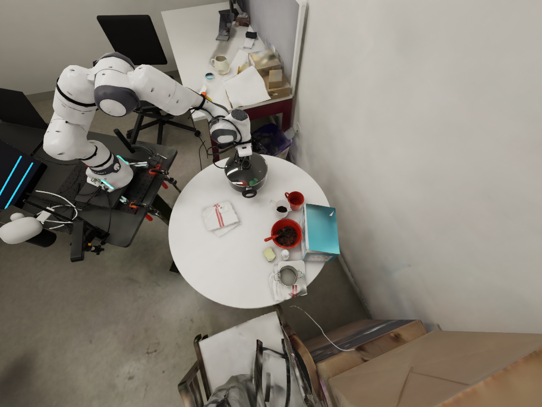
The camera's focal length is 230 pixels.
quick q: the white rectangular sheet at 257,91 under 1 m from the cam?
no
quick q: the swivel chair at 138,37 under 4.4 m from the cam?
yes
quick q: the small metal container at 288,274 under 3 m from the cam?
yes
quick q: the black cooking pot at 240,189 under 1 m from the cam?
no
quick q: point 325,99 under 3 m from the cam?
yes
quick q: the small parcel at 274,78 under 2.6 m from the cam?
yes
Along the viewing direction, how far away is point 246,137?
1.04 m
